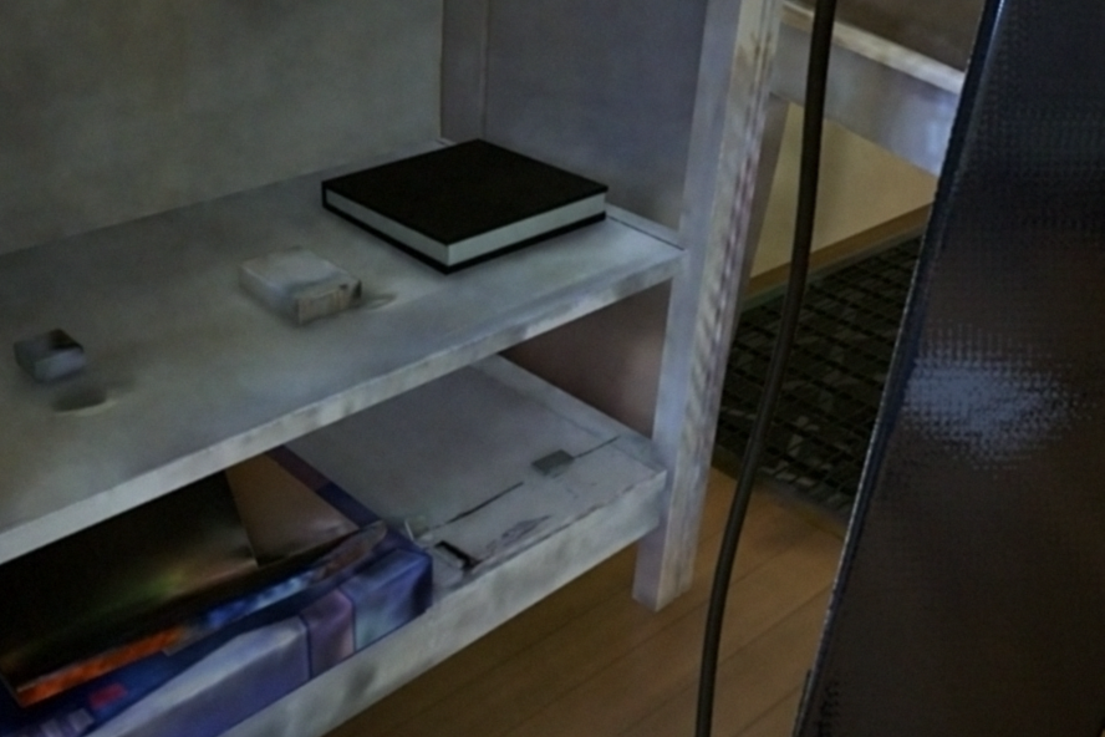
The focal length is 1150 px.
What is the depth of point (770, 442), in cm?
124.0
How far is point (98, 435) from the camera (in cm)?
60.3
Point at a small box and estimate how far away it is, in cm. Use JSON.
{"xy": [294, 286], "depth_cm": 72.0}
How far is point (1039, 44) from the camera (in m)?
0.235
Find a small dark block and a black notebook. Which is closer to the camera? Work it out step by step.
Small dark block: pixel (55, 345), depth ≈ 65.1 cm
Black notebook: pixel (517, 211), depth ≈ 81.6 cm
Comparison: 65.1 < 81.6
Closer: small dark block
